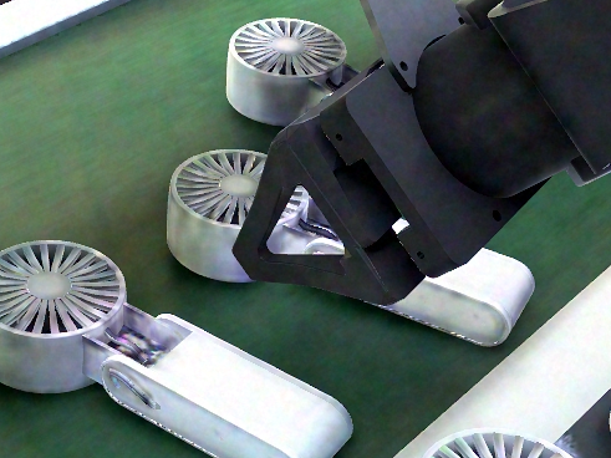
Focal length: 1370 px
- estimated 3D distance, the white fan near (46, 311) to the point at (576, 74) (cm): 27
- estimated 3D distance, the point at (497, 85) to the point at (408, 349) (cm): 22
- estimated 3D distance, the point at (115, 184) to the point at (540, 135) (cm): 35
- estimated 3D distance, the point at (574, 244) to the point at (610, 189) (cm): 6
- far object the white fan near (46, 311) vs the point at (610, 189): point at (610, 189)
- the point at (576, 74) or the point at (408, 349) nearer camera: point at (576, 74)
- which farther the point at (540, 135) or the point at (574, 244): point at (574, 244)
